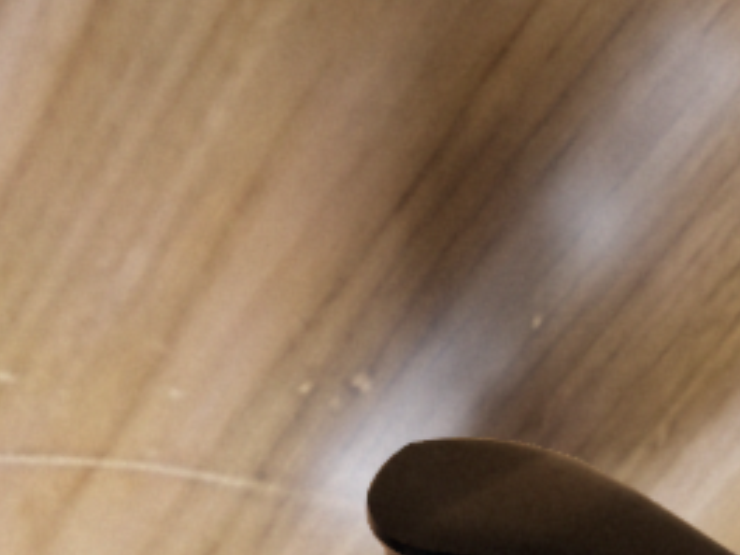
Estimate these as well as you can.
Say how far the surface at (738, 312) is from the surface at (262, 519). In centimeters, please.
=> 9.7cm
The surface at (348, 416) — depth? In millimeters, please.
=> 138mm
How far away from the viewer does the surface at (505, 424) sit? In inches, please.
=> 5.2in
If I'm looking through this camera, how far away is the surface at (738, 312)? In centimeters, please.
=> 12.0cm
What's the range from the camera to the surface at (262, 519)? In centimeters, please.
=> 14.6cm
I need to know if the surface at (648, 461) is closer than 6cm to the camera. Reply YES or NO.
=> NO
